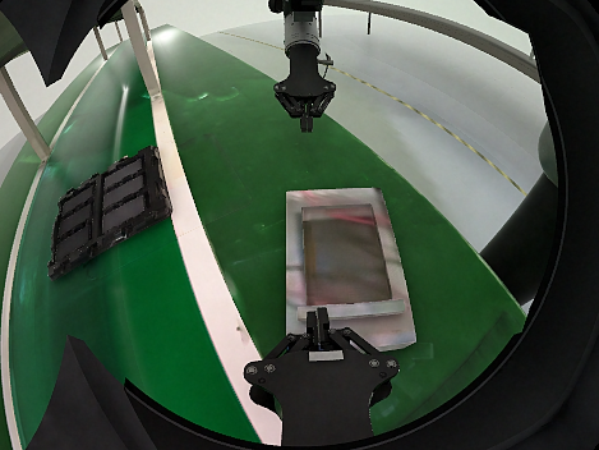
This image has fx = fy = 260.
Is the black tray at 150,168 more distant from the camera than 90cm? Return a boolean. false
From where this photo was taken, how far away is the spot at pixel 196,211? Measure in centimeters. approx. 34.7cm
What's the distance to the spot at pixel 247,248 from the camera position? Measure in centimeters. approx. 30.9cm
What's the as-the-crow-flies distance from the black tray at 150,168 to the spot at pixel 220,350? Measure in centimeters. approx. 34.3cm
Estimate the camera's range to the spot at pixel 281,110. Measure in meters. approx. 0.510m
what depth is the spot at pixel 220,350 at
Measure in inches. approx. 9.2in
